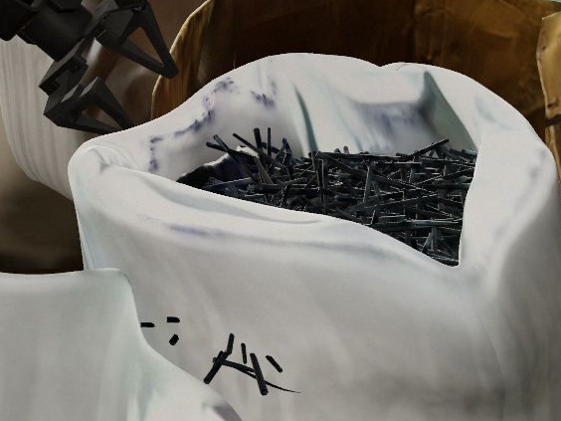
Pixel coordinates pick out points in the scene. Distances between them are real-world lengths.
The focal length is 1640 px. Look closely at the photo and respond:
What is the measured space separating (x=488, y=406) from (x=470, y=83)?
326mm

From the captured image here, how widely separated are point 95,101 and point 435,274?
0.53 m

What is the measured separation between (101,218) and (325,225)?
0.17 metres

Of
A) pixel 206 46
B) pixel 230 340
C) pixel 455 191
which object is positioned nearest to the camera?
pixel 230 340

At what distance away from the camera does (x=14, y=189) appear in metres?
2.16

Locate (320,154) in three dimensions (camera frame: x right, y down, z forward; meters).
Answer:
(0.031, -0.042, 1.251)

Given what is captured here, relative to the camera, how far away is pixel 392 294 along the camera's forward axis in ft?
3.47

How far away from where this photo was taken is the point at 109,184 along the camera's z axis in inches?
45.59

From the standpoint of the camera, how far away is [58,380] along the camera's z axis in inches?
44.11

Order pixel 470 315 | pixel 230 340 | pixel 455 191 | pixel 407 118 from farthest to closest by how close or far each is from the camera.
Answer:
pixel 407 118, pixel 455 191, pixel 230 340, pixel 470 315

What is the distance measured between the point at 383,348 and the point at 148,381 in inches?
6.36

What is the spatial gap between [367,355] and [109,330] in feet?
0.60

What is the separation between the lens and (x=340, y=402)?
1118 millimetres

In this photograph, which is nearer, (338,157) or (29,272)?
(338,157)

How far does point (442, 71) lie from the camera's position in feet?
4.40

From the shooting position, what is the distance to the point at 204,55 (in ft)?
6.24

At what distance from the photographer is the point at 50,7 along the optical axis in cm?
150.6

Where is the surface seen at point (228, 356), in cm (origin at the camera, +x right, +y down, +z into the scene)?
(-3.6, 10.1, 114.0)

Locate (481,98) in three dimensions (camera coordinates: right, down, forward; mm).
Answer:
(160, -89, 1297)

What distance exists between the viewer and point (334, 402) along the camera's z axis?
3.672 feet

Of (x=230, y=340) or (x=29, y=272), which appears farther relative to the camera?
(x=29, y=272)

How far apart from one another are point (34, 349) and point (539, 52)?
0.93 m

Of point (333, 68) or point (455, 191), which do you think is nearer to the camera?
point (455, 191)
